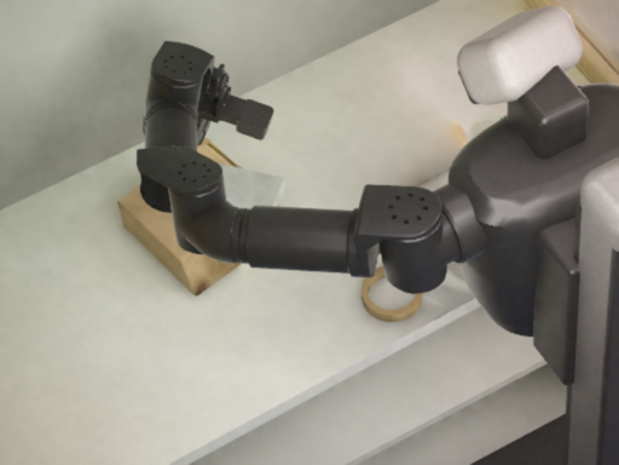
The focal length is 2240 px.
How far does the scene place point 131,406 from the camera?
343.3cm

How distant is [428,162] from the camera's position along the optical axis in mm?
3669

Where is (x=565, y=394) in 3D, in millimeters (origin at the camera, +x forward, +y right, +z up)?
(4218, 481, -304)

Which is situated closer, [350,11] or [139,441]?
[139,441]

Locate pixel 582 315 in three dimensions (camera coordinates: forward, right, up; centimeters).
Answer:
(297.9, 36.2, -11.0)

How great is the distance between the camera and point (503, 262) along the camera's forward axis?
3.00 metres

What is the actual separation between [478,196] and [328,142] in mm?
784

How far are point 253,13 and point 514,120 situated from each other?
0.78 meters

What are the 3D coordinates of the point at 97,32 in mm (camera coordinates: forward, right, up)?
(3485, -330, 311)

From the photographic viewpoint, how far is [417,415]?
3.81 metres

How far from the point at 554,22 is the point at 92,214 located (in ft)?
3.27

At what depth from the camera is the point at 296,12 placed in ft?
12.14

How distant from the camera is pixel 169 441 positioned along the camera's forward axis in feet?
11.13

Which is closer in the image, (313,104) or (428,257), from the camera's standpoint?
(428,257)

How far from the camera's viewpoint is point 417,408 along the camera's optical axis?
150.22 inches

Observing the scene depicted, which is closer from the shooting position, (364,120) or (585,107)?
(585,107)

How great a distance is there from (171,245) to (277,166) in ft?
0.88

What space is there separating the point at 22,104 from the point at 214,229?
63.7cm

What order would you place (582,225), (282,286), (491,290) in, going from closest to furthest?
(582,225) < (491,290) < (282,286)

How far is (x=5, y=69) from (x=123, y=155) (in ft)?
1.14

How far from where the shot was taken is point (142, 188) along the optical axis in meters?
3.12

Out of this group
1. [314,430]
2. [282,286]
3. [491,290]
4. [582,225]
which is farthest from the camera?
[314,430]

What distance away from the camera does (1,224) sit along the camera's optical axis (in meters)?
3.65
